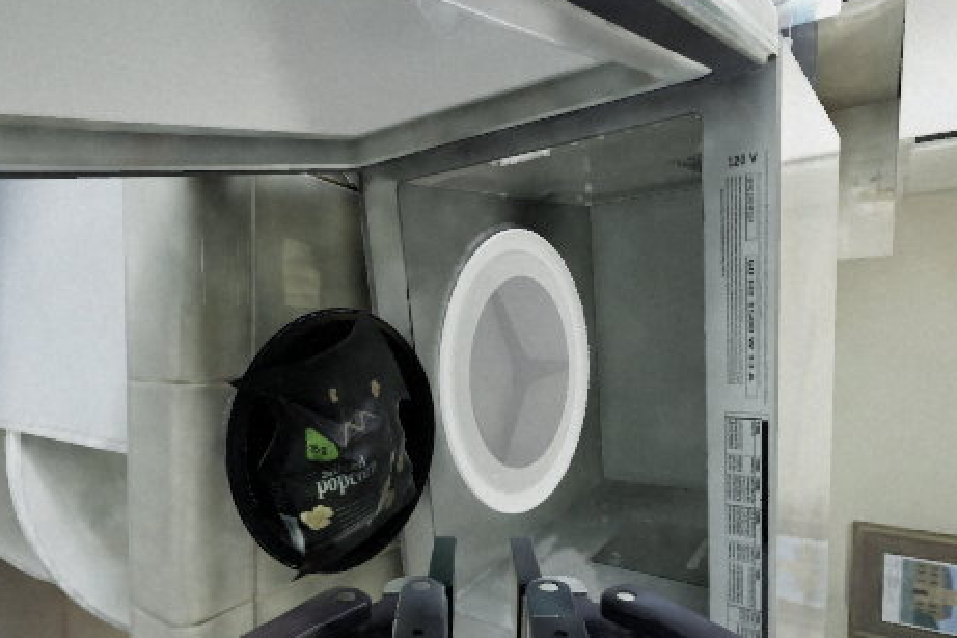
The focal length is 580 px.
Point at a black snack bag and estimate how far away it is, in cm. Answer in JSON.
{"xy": [324, 410], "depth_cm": 35.5}
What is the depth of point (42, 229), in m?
0.499
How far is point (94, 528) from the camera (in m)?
0.613
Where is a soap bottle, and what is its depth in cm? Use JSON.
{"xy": [806, 5], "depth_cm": 141.2}
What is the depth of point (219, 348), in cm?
37.4
